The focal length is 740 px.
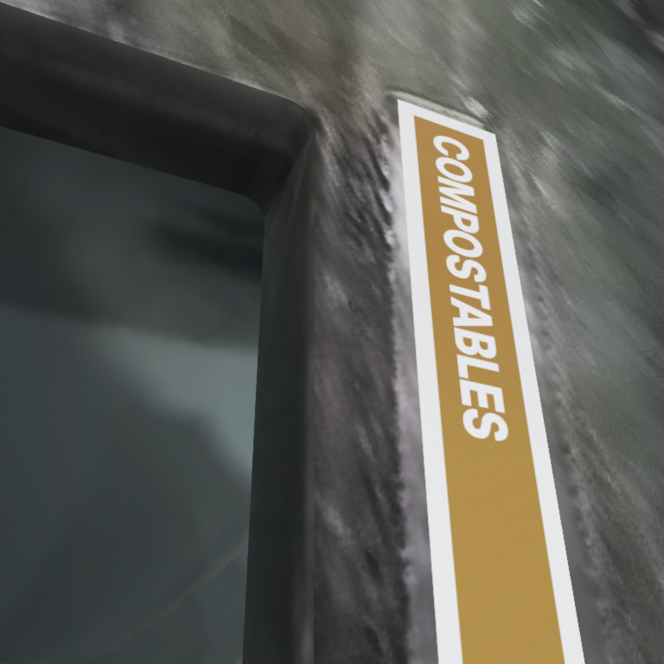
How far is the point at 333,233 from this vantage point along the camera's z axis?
167mm

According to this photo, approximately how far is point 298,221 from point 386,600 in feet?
0.297

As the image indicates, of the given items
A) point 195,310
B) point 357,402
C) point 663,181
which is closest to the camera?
point 357,402

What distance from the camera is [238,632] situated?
14.46 inches

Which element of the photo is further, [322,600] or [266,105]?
[266,105]

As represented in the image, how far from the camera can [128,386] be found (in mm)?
346

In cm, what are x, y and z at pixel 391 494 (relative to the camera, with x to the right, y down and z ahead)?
(1.1, 3.1, 13.9)

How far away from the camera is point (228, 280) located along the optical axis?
1.053ft

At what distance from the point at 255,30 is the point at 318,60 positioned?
18 mm

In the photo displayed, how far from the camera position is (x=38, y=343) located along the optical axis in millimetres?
327

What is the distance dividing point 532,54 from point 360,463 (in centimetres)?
16.9

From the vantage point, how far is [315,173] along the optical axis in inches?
6.86

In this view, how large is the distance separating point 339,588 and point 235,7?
147mm

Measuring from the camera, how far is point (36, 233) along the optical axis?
0.294 m

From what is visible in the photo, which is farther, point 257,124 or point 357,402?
point 257,124

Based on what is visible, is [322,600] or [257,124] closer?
[322,600]

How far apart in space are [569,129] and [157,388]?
0.218m

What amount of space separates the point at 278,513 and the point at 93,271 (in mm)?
195

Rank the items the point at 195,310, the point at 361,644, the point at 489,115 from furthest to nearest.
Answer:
1. the point at 195,310
2. the point at 489,115
3. the point at 361,644

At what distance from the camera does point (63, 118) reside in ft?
0.615

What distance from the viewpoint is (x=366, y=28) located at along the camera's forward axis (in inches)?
8.36

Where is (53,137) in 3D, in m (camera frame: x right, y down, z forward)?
(-0.073, -0.051, 0.193)

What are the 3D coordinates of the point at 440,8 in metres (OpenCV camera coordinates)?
(0.035, -0.103, 0.235)
